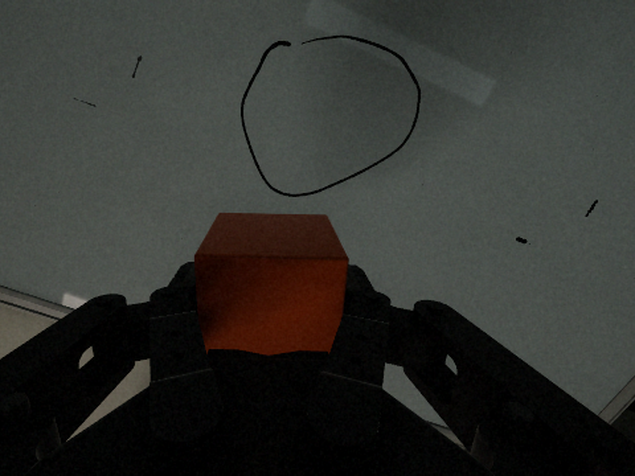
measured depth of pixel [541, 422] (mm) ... 73
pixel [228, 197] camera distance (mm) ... 220
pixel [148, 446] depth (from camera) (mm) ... 58
